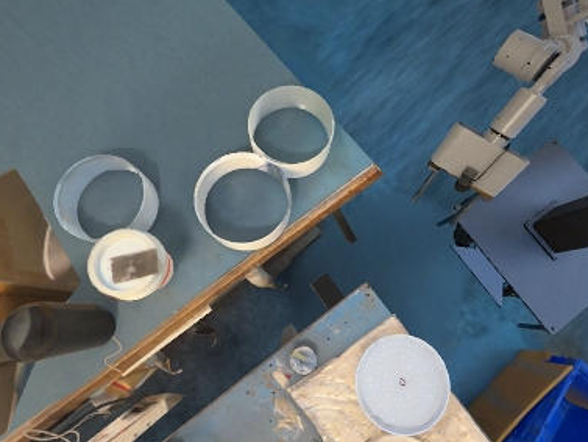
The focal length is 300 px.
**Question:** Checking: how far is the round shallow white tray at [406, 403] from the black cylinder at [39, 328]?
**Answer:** 64cm

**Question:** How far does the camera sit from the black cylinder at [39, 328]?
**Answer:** I'd say 46cm.

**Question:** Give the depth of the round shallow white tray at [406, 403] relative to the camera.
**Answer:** Somewhere near 54cm.

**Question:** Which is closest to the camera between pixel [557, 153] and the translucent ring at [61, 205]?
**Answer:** Pretty sure it's the translucent ring at [61, 205].

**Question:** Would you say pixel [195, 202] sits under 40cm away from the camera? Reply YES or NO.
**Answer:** NO

